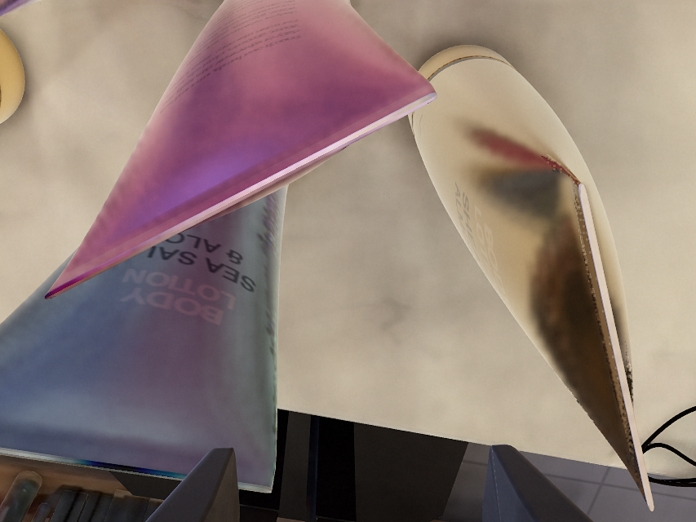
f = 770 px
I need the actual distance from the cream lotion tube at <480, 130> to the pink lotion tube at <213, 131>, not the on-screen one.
Around 7.7 centimeters.
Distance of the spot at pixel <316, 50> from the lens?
Around 15.1 centimeters.
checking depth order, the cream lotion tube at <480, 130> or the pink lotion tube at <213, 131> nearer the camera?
The pink lotion tube.
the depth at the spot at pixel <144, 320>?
Around 18.1 centimeters.
